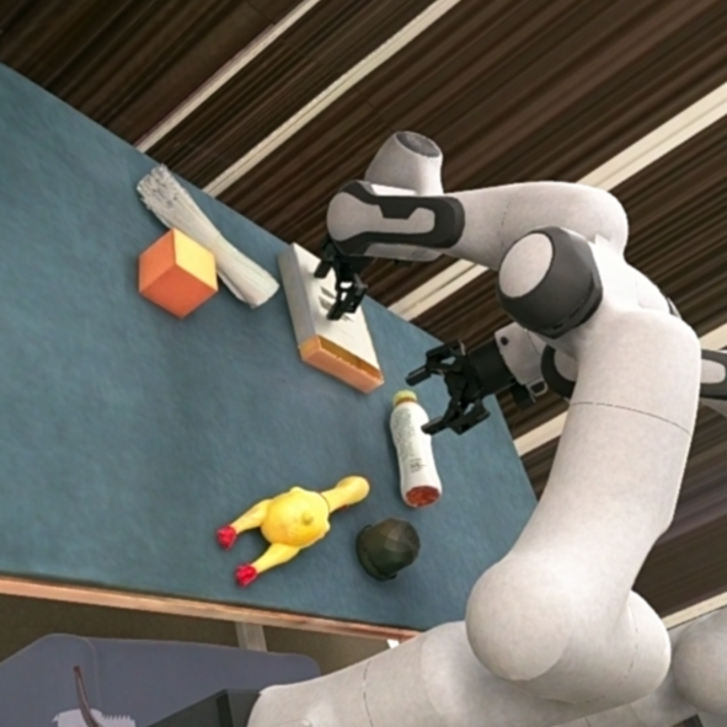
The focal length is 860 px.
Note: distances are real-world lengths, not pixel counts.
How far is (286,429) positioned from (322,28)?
2.725ft

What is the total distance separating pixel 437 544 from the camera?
4.623 ft

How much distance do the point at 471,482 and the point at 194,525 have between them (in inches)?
32.15

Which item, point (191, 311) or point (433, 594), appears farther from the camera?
point (433, 594)

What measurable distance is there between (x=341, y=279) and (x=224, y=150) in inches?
29.68

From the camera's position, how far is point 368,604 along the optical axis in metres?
1.152

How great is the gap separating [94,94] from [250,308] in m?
0.519

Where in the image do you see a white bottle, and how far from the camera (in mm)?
(421, 493), 1384 mm

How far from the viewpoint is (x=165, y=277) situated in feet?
3.558

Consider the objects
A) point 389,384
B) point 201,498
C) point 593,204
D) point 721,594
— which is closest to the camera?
point 593,204

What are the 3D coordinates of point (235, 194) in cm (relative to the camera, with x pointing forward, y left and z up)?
(216.1, 32.2, 42.4)

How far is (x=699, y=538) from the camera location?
203.8 cm

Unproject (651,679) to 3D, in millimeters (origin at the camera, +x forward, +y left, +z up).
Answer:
(746, -251, -275)

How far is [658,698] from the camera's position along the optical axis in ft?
3.719

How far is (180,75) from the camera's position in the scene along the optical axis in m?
1.511

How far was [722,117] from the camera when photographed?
1767 mm

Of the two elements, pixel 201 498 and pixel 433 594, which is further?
pixel 433 594

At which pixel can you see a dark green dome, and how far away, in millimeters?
[383, 545], 1170 millimeters

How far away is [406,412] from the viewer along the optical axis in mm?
1460

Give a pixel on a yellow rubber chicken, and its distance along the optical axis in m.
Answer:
(309, 513), 1.014 m
